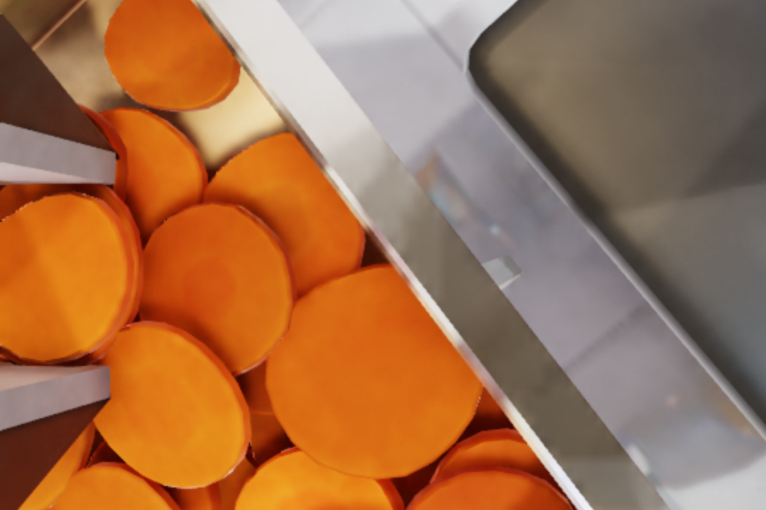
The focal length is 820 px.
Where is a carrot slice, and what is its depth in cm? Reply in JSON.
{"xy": [43, 298], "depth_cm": 15.2}
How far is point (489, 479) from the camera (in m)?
0.144
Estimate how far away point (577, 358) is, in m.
0.996
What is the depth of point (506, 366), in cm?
12.2
